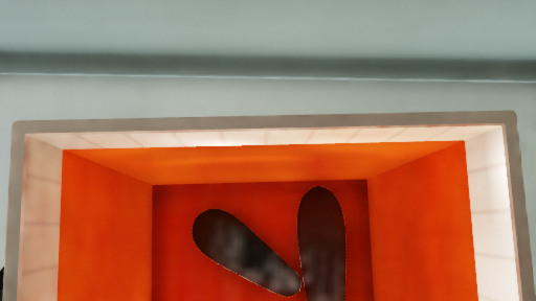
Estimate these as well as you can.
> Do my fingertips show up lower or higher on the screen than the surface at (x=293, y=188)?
Lower.
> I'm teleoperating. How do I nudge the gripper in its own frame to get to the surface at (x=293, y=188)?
Right 0.002m, down 0.011m, forward 0.067m.
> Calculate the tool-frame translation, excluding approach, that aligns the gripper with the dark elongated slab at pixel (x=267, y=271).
Left 0.006m, down 0.031m.
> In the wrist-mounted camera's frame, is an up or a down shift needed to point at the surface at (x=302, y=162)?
Up.
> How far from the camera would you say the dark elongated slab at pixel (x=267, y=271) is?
0.153m.
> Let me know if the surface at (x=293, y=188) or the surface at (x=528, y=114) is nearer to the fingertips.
The surface at (x=293, y=188).
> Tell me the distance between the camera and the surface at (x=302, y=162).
0.112m.
